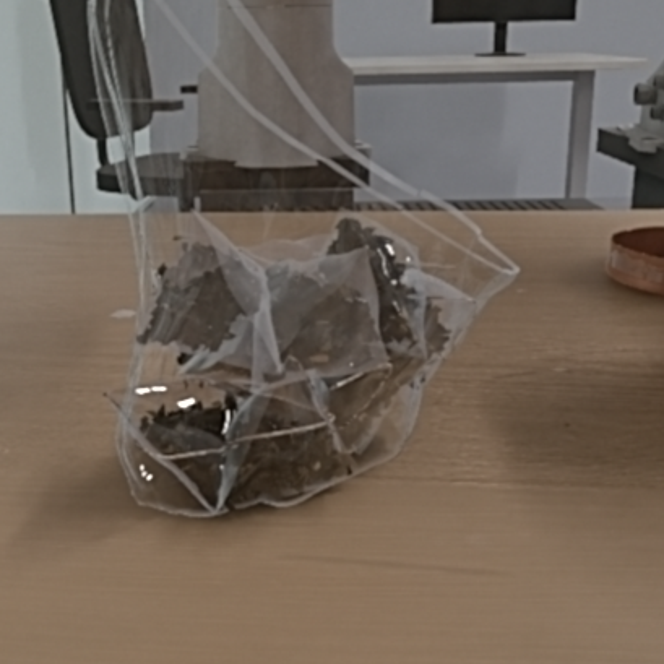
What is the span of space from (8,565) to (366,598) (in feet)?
0.325

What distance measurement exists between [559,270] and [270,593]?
1.154 ft

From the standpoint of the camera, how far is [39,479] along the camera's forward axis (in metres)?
0.291

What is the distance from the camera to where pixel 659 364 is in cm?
39.7

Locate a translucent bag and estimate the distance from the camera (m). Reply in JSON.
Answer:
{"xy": [319, 461], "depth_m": 0.278}

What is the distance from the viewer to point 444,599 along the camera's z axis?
0.784ft

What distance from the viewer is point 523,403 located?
0.356 m

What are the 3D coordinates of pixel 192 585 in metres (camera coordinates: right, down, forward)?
(-0.038, 0.067, 0.241)

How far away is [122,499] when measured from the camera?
281 mm

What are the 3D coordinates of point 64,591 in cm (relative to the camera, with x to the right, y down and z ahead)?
(-7.2, 6.9, 23.6)

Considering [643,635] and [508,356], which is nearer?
[643,635]

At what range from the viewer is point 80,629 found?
0.222 metres

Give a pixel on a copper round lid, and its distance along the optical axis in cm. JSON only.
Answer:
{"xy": [637, 265], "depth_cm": 49.7}

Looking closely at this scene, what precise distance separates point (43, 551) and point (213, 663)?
69 millimetres

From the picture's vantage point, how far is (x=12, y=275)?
522 millimetres

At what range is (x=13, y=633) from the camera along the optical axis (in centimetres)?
21.9

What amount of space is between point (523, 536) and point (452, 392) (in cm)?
10.4
